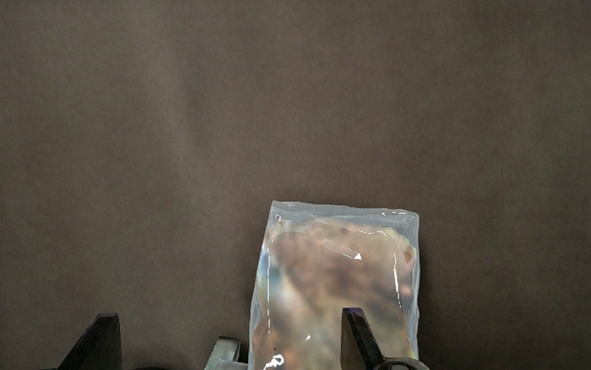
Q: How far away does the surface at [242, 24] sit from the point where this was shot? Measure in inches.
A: About 7.7 inches.
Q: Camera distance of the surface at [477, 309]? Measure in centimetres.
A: About 22.0 centimetres.
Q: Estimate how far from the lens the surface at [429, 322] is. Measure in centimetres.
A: About 22.4 centimetres.
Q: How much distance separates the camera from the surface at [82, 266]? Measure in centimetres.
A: About 23.5 centimetres.
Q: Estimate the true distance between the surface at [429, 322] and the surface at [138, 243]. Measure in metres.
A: About 0.153 metres.
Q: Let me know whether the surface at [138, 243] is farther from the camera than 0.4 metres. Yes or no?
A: No.
